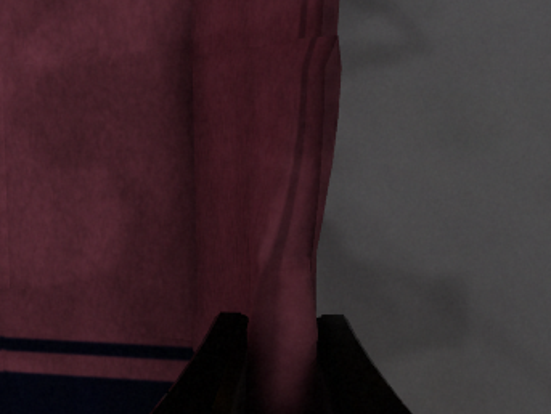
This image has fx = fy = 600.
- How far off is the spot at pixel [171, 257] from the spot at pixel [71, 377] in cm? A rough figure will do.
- approx. 6 cm
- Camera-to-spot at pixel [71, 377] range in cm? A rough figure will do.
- approx. 20 cm
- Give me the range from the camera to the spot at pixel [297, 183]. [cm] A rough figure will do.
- approx. 12 cm
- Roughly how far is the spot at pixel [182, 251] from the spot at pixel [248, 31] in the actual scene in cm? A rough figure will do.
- approx. 7 cm
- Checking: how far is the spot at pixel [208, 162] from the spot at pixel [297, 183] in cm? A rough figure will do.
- approx. 5 cm
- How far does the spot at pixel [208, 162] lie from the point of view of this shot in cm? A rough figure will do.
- approx. 16 cm
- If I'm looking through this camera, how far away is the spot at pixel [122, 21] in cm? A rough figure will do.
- approx. 18 cm
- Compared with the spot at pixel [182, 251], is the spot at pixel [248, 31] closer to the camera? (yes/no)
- yes
